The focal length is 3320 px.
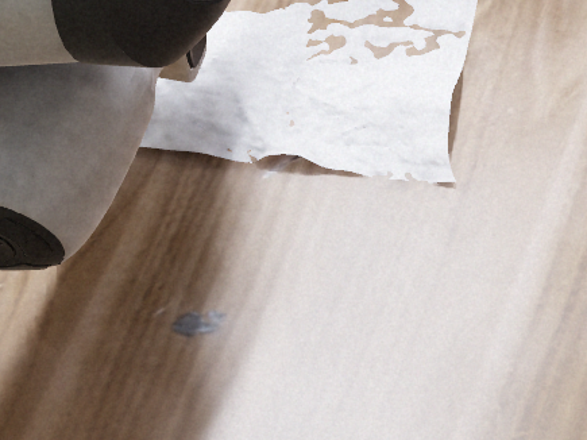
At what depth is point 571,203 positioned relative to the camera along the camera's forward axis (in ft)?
4.955

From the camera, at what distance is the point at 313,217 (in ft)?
4.947

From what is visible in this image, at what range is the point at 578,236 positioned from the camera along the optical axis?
149.8 cm

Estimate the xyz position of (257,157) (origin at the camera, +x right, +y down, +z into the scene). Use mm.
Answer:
(-17, -29, 1532)

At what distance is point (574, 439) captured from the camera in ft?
4.676

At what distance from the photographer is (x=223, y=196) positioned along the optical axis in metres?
1.517

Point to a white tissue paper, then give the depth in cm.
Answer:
(234, 70), 155.5 cm

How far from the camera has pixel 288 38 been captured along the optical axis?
5.178 ft

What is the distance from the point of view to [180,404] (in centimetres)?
144.2

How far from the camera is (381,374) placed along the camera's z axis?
1450 mm

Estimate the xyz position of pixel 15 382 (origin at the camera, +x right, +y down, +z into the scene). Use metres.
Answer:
(-0.121, 0.070, 1.451)

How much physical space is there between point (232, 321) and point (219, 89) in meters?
0.130
